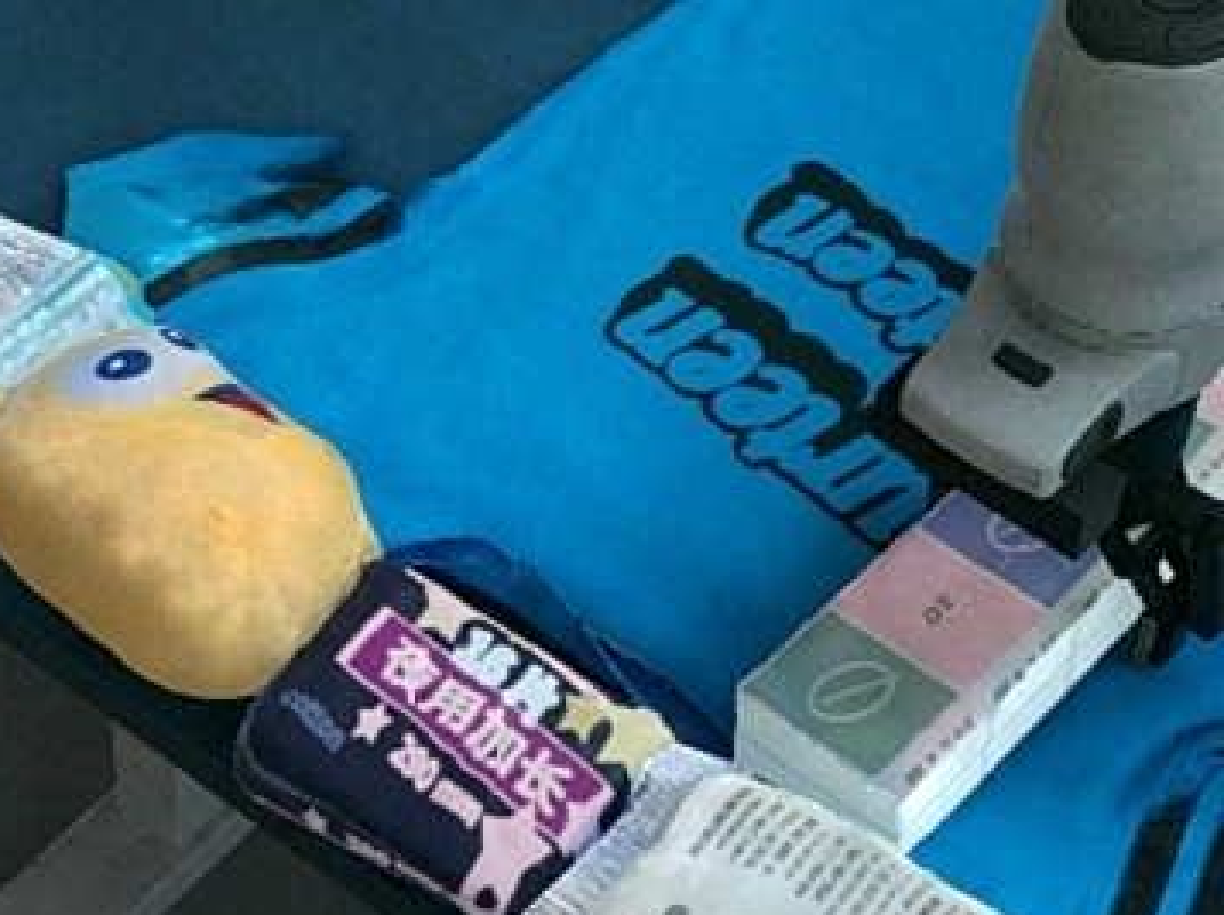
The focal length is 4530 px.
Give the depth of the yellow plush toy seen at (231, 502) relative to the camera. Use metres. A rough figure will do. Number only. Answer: 1.7
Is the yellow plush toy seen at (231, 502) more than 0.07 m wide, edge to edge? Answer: yes
